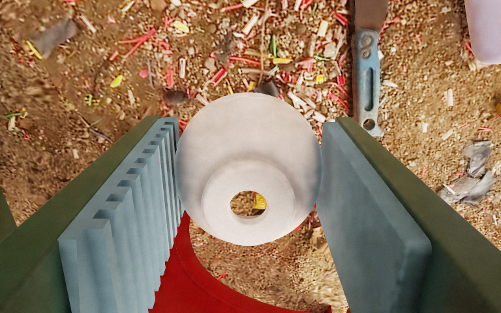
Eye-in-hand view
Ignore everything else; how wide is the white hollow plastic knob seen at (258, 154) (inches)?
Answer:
Maybe 1.2 in.
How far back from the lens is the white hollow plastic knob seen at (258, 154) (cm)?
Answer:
6.7 cm from the camera.
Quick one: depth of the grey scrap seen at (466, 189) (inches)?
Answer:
15.8 in or so.
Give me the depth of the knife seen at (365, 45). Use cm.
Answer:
32.8 cm, roughly.
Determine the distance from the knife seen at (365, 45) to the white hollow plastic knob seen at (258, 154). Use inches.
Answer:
My estimate is 11.8 in.
